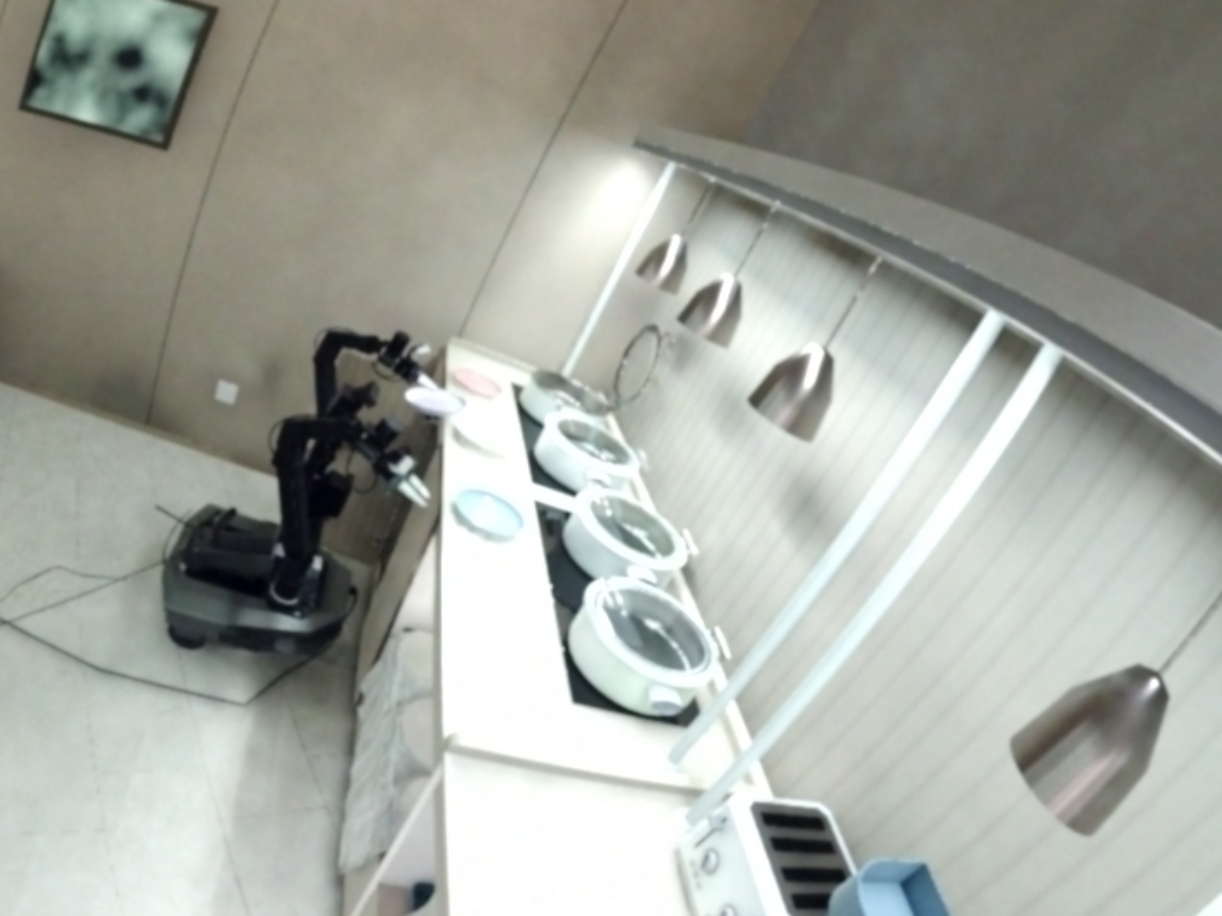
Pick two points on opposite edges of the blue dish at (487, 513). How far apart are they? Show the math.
True size ≈ 19.7 cm
Edge pixels: (455, 495), (523, 529)
Size in pixels = √((523 - 455)² + (529 - 495)²) = 76 px
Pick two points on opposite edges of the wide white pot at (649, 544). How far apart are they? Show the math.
True size ≈ 30.7 cm
Edge pixels: (572, 518), (676, 570)
Size in pixels = √((676 - 572)² + (570 - 518)²) = 116 px
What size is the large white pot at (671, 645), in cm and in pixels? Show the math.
True size ≈ 30.8 cm
Edge pixels: (580, 610), (701, 686)
Size in pixels = √((701 - 580)² + (686 - 610)²) = 143 px
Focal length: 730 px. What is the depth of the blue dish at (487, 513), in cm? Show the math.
Depth = focal length · true size / size in pixels = 730 · 19.7 / 76 = 189.2 cm
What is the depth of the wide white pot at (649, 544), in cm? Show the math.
Depth = focal length · true size / size in pixels = 730 · 30.7 / 116 = 193.2 cm
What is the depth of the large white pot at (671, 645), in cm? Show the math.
Depth = focal length · true size / size in pixels = 730 · 30.8 / 143 = 157.2 cm
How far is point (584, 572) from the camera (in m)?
1.884
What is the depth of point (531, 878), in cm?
104.3
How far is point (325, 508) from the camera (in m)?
2.139
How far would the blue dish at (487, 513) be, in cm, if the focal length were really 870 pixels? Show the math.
Depth = focal length · true size / size in pixels = 870 · 19.7 / 76 = 225.5 cm
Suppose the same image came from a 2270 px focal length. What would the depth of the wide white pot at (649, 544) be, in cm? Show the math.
Depth = focal length · true size / size in pixels = 2270 · 30.7 / 116 = 600.8 cm
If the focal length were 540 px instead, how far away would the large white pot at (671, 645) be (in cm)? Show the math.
Depth = focal length · true size / size in pixels = 540 · 30.8 / 143 = 116.3 cm
